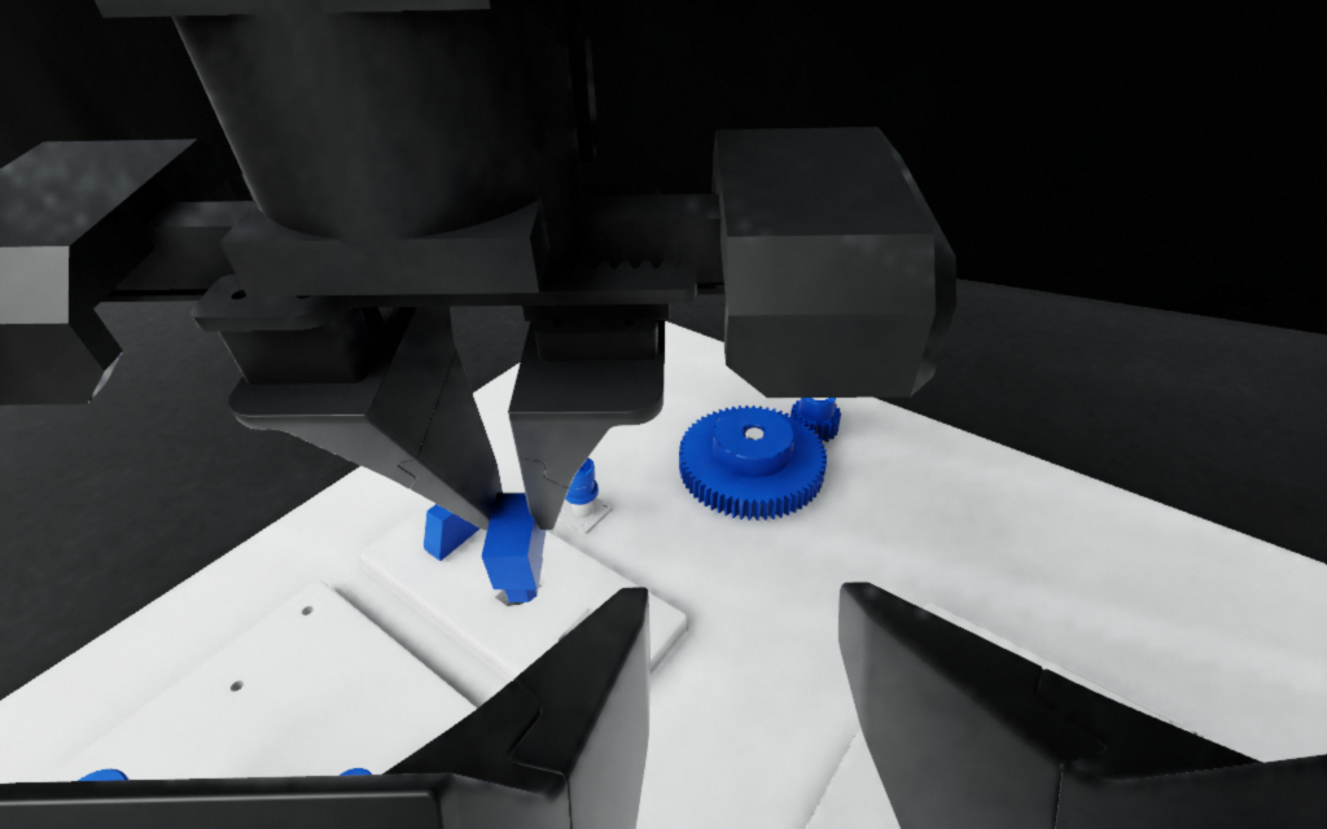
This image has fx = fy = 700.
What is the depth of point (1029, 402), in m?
0.349
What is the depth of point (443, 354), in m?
0.168
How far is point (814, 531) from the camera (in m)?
0.278
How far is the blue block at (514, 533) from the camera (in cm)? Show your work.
Real size ~ 3.0 cm
Endpoints: (507, 598), (519, 492)
Size in pixels = sqrt((519 - 507)**2 + (598 - 492)**2) = 107 px
Distance = focal length * real size / size in pixels = 700 * 3.0 / 107 = 19.6 cm
